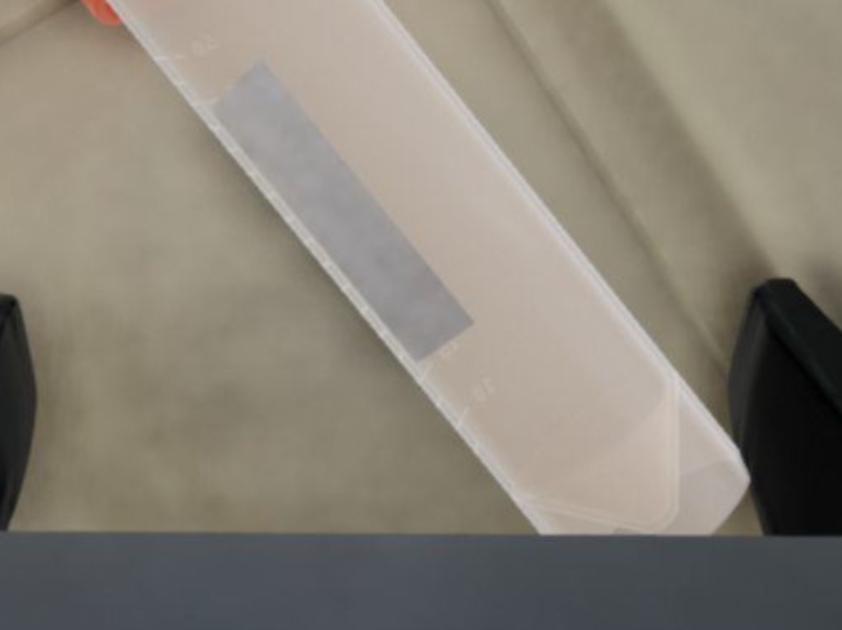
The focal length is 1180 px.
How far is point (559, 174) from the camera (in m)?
0.177
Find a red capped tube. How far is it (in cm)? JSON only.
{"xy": [290, 54], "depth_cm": 14.9}
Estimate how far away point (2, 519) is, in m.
0.149
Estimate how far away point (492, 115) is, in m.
0.178
